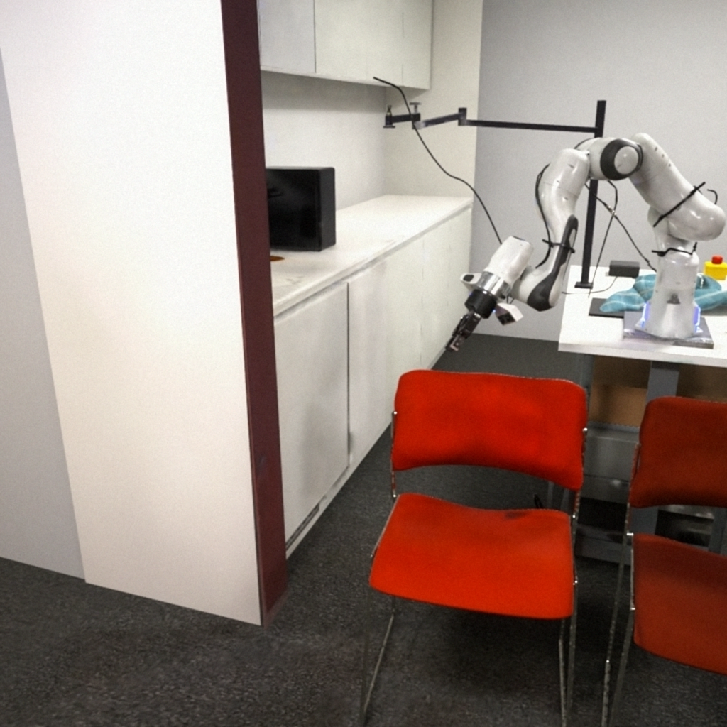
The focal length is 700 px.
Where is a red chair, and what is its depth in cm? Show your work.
Position in the image: (476, 571)
Edge pixels: (375, 545), (574, 557)
Apparent span = √((574 - 375)² + (557 - 545)²) = 199 px
Physical span ≈ 44.4 cm
Distance = focal length × physical span / apparent span = 700 × 44.4 / 199 = 156.2 cm
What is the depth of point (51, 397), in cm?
201.9
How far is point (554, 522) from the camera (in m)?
1.729
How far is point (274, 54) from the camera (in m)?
2.360
